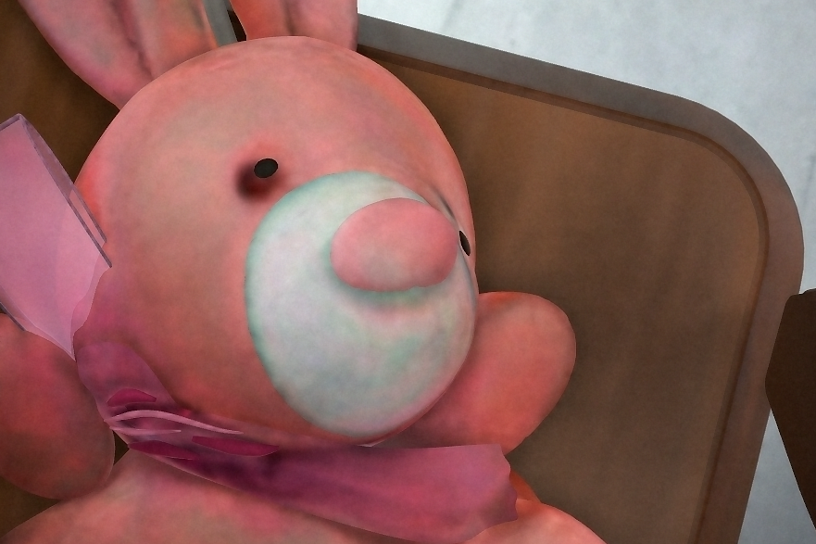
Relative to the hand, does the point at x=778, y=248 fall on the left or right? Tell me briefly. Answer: The point at x=778, y=248? right.
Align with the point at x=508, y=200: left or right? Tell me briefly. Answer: Hmm, right.
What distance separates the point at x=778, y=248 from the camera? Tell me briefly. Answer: Close to 4.0 in.
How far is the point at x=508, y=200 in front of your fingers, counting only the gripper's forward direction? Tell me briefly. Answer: 0.6 in ahead.
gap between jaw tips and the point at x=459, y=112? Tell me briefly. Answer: About 1.0 in straight-line.
